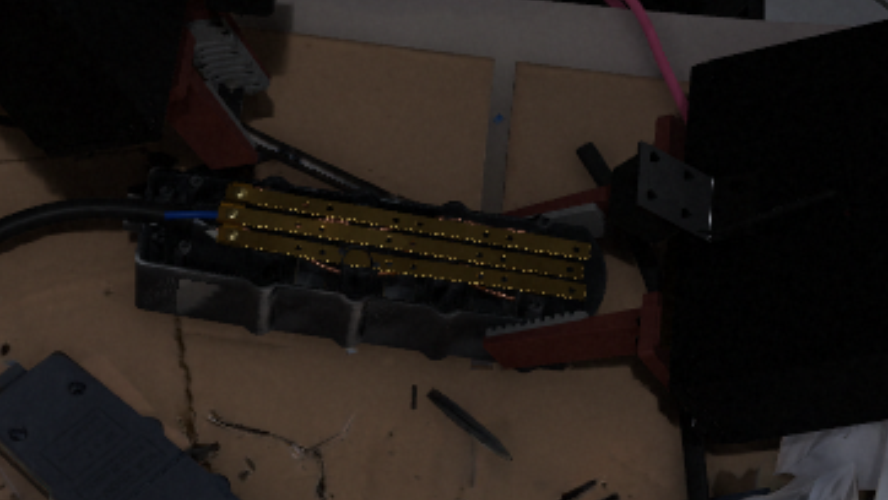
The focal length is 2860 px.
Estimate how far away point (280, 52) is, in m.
1.15
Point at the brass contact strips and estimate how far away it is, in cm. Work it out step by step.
Pixel: (531, 280)
Edges: (186, 210), (583, 277)
Span in the image = √((583 - 186)² + (277 - 210)²) = 403 px
True span ≈ 14.9 cm
Distance from the camera = focal length · true span / span in the image = 2860 · 14.9 / 403 = 105.7 cm
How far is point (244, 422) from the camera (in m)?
1.06
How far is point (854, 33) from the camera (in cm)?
102.9
